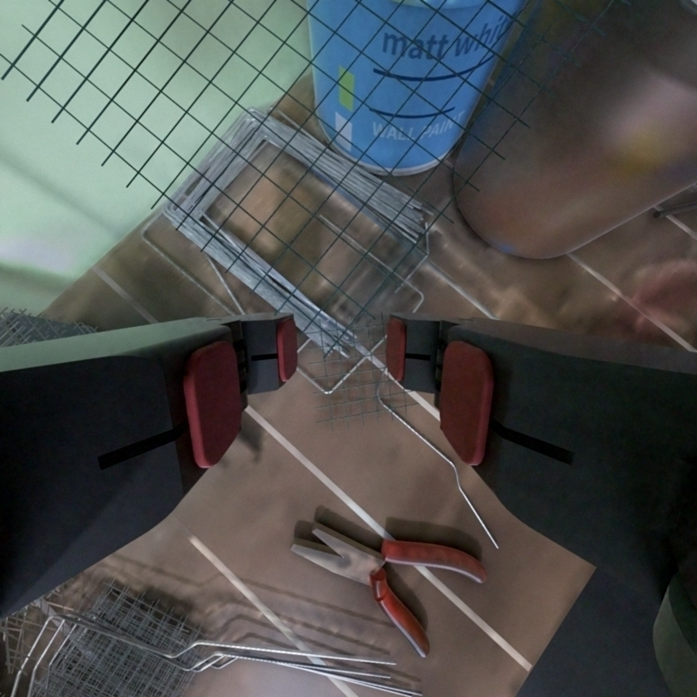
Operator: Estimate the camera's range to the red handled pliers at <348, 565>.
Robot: 174 mm.
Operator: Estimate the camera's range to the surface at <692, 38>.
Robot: 93 mm.
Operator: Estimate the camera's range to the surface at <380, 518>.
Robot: 187 mm.
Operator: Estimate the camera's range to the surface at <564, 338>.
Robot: 66 mm.
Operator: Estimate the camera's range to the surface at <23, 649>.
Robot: 169 mm.
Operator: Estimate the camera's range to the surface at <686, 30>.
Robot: 92 mm.
